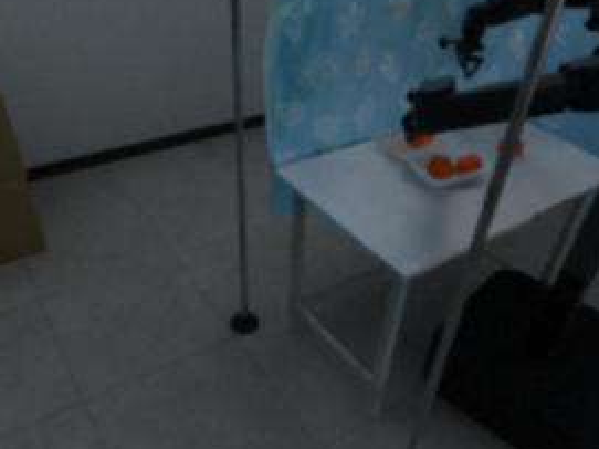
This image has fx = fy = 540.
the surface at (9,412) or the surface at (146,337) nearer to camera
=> Pretty sure it's the surface at (9,412).
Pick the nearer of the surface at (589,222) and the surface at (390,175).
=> The surface at (589,222), I think.
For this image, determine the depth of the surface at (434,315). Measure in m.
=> That's 2.28 m.
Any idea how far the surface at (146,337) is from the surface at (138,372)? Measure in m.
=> Just about 0.18 m.
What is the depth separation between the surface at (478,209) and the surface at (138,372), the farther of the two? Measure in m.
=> Around 0.35 m, I think.
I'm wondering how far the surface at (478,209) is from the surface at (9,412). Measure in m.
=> Close to 1.69 m.
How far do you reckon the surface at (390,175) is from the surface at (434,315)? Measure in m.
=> Around 0.81 m.
